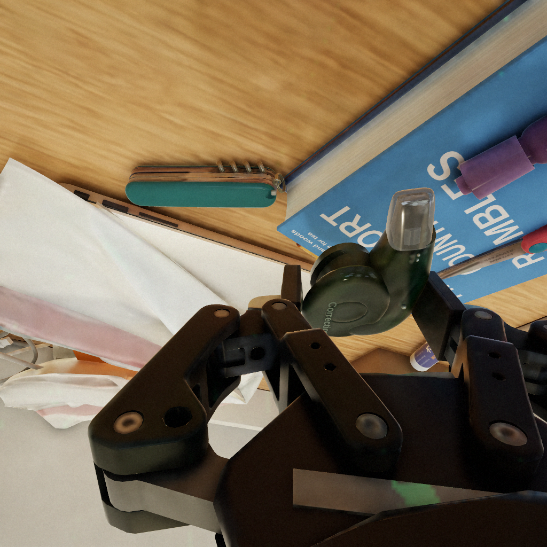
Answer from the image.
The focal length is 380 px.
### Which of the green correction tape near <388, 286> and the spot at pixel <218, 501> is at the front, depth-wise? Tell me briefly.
That's the spot at pixel <218, 501>.

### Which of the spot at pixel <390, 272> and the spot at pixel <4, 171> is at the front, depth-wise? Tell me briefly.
That's the spot at pixel <390, 272>.

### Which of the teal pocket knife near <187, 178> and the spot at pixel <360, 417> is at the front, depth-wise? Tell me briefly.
That's the spot at pixel <360, 417>.

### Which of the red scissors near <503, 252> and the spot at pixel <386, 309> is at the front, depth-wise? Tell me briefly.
That's the spot at pixel <386, 309>.

